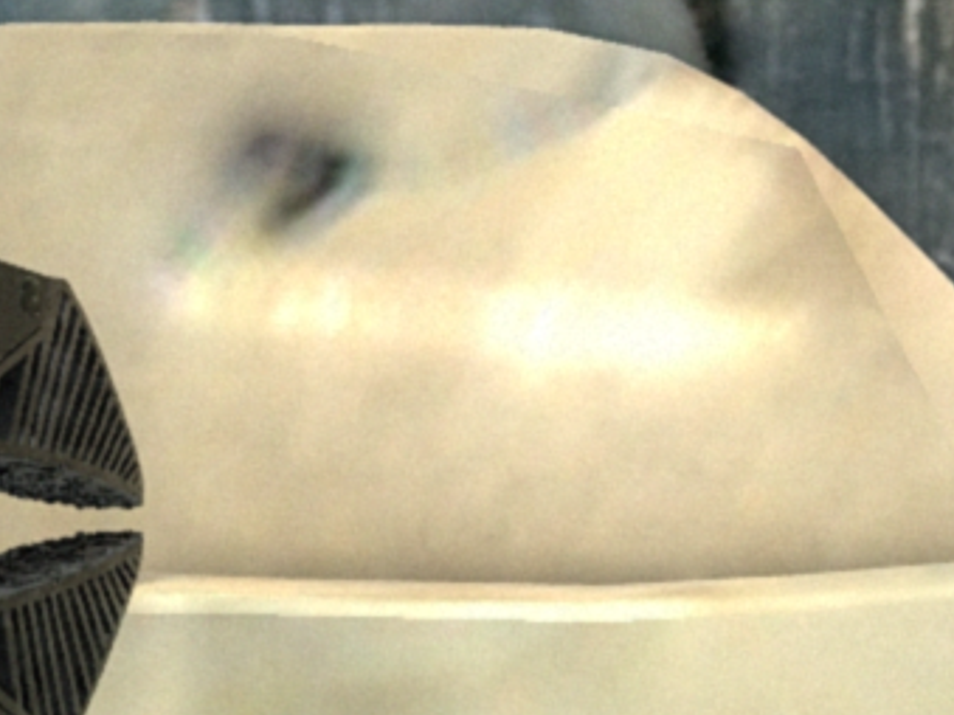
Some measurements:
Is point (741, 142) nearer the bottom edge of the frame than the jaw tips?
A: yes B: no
B
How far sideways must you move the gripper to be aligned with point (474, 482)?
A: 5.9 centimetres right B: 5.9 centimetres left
A
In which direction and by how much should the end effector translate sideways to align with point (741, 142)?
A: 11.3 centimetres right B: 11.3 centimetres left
A
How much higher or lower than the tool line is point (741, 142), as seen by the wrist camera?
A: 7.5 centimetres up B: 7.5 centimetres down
A
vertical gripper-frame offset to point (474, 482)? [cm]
0.7 centimetres up
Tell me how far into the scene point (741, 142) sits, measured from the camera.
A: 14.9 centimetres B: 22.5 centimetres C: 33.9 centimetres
B
